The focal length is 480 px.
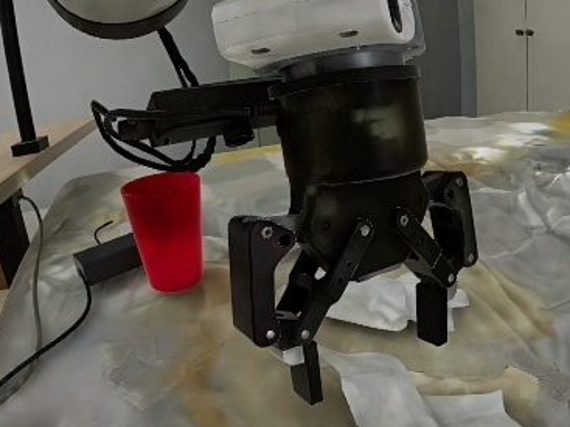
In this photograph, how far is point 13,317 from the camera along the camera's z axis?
465 mm

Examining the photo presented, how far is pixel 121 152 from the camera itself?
0.310m

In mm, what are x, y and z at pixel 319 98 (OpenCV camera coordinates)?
(15, -50, 205)

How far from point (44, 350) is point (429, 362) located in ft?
1.109

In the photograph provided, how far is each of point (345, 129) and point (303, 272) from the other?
8.0 cm

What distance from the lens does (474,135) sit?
106.5cm

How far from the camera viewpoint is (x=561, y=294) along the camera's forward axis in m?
0.461

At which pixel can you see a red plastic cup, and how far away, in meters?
(174, 229), 0.425 meters

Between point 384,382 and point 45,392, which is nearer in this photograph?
point 384,382

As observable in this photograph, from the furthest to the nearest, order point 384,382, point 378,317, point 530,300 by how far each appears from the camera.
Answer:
point 530,300 > point 378,317 > point 384,382

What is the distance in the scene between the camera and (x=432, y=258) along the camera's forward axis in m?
0.252

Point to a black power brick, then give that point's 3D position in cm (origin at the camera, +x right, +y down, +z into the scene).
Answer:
[126, 256], at (-17.5, 4.8, 50.7)

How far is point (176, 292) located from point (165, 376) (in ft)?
0.369

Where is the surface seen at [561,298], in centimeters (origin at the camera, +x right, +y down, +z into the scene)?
(30.3, 8.8, 45.6)

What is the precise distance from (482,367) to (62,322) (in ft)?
1.301

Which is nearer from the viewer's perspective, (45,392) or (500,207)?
(45,392)

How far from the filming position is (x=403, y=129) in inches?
8.17

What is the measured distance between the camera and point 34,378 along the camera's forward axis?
1.188ft

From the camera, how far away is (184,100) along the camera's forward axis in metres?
0.257
